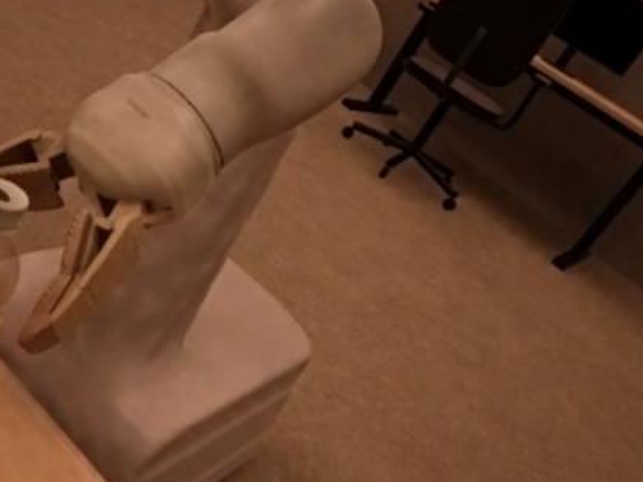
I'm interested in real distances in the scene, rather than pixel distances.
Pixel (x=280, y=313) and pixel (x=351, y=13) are 82 cm apart.
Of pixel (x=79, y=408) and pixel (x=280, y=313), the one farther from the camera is pixel (x=280, y=313).
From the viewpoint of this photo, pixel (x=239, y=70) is 46 cm away.
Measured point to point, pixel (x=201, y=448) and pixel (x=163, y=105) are 65 cm apart.
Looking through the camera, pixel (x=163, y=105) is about 45 cm away.
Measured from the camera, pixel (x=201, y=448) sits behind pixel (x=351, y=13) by 51 cm.
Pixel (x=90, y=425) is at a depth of 87 cm.
